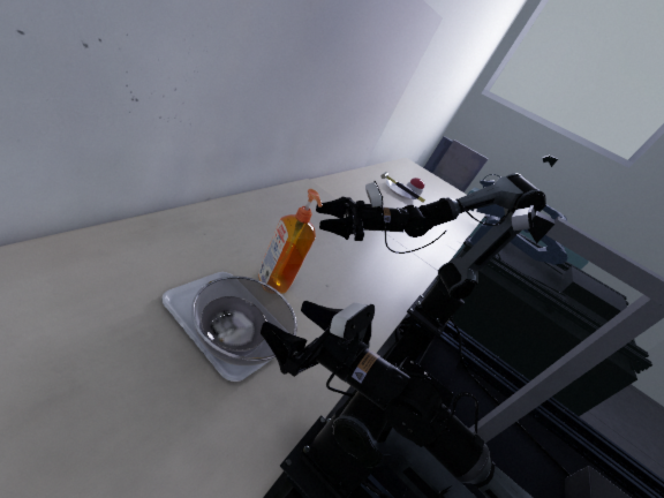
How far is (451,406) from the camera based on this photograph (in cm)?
86.6

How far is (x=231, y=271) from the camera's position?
2.934ft

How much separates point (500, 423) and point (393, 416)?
0.42 metres

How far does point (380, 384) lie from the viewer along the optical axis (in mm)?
470

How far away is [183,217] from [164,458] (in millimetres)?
646

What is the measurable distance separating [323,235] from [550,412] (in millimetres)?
831

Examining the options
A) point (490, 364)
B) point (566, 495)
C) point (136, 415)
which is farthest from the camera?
point (490, 364)

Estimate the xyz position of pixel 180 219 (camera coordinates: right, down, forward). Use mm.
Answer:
(-434, -84, 968)

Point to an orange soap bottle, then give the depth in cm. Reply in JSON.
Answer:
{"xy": [274, 273], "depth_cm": 85.3}

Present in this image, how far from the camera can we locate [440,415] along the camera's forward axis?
44.8cm

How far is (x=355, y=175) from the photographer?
1898 mm

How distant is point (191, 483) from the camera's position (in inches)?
19.96

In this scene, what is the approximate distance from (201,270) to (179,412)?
361 mm

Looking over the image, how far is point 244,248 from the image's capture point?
0.99 meters

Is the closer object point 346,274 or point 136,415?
point 136,415

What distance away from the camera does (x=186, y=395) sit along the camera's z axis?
60.0 centimetres

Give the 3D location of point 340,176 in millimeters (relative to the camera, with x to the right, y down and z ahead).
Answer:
(37, -366, 1791)

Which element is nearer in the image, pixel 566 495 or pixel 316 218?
pixel 566 495
